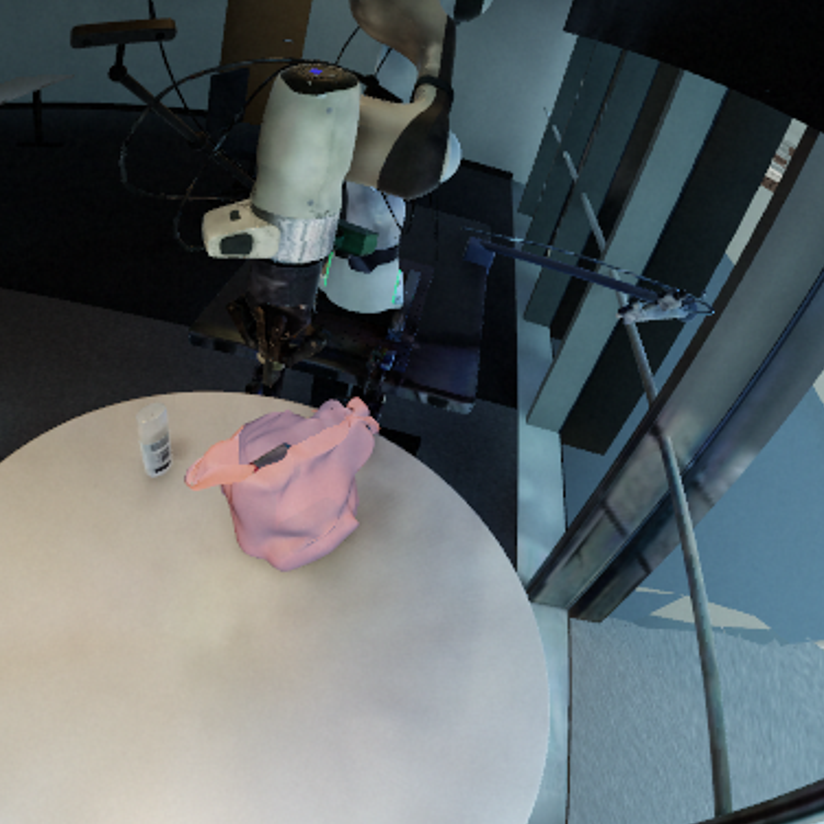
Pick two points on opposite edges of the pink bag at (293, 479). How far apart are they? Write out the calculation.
True span ≈ 22.9 cm
Opposite edges: (234, 531), (368, 416)
Span in pixels = √((368 - 234)² + (531 - 416)²) = 177 px
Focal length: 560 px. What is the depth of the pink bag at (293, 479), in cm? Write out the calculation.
Distance = focal length · true span / span in pixels = 560 · 22.9 / 177 = 72.5 cm
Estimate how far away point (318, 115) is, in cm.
39.5
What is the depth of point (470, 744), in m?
0.627
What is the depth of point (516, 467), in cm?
249.2
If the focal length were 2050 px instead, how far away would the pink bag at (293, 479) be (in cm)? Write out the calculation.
Distance = focal length · true span / span in pixels = 2050 · 22.9 / 177 = 265.2 cm
